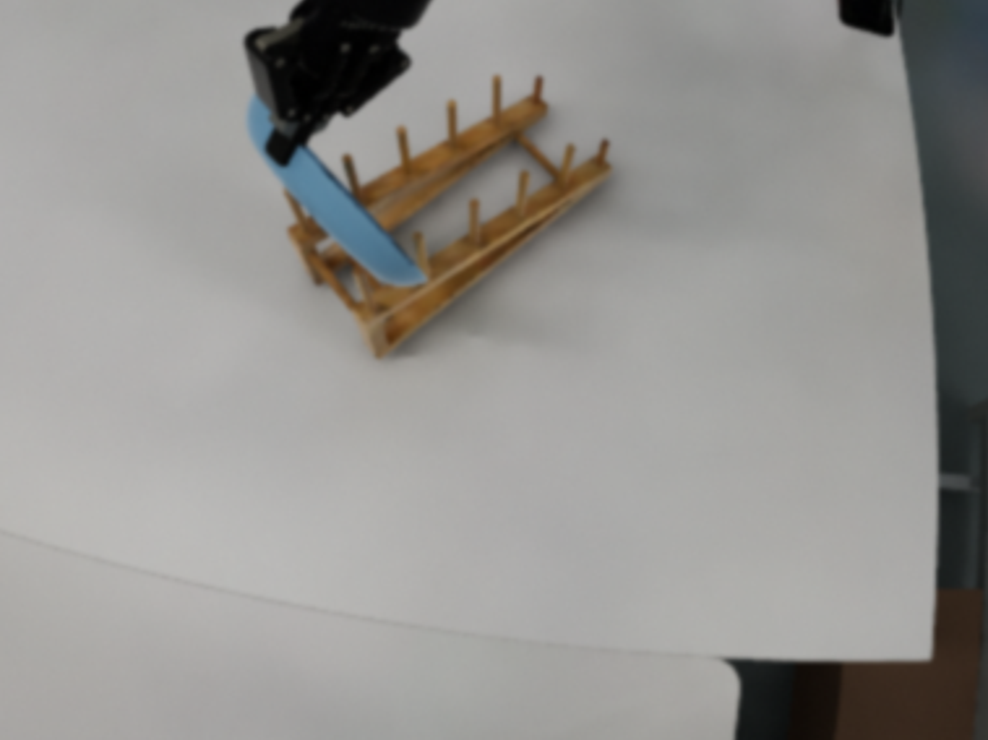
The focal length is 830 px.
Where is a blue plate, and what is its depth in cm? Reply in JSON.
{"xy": [321, 204], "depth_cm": 53.3}
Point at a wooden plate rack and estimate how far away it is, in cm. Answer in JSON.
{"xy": [405, 199], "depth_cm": 82.0}
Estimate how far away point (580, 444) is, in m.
0.749
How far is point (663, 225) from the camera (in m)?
0.837
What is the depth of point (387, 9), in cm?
44.6
